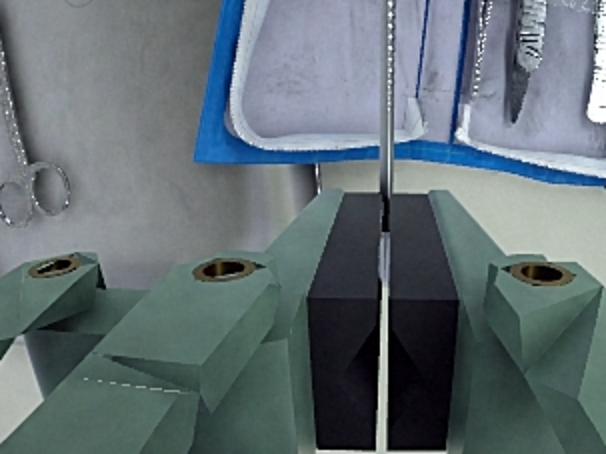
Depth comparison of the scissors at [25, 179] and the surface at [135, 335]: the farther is the scissors at [25, 179].
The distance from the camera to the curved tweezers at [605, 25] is 16.3 centimeters.
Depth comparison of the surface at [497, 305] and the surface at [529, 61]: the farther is the surface at [529, 61].
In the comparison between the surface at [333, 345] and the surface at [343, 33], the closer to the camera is the surface at [333, 345].
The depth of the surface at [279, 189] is 19.0 centimeters.
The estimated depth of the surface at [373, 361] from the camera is 7.3 centimeters.
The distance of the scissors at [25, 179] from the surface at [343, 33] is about 15.6 centimeters.
